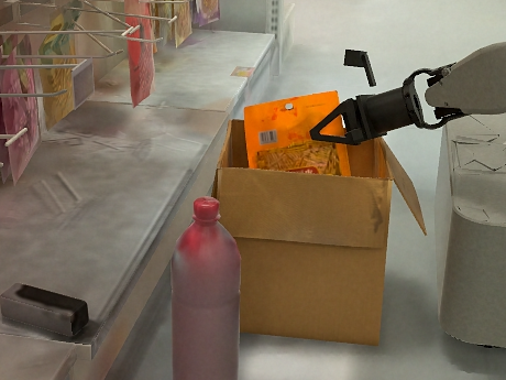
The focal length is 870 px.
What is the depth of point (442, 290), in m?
1.254
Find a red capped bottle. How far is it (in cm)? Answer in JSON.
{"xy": [194, 312], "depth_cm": 107.8}
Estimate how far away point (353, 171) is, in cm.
142.2
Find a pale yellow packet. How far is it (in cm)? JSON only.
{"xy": [186, 31], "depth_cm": 216.4}
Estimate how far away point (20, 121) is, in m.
1.308
